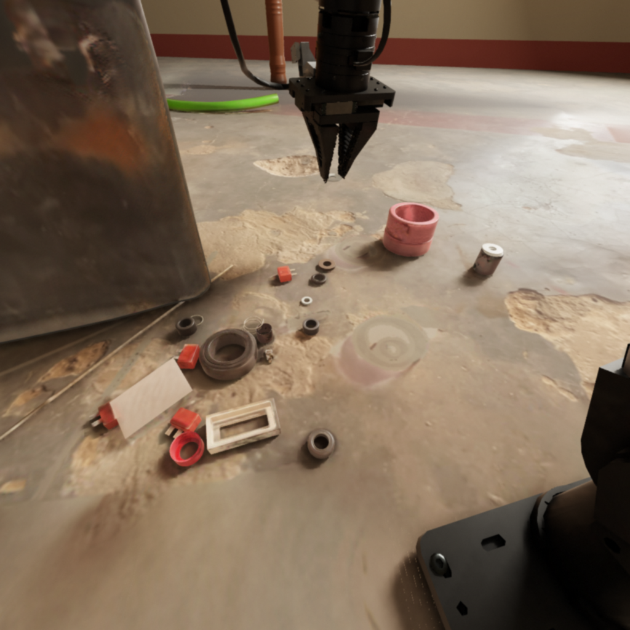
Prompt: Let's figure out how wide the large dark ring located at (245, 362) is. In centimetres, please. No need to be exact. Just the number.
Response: 6

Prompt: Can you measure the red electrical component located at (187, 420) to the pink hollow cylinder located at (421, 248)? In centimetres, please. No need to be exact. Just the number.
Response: 36

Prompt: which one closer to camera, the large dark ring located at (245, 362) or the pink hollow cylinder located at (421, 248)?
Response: large dark ring

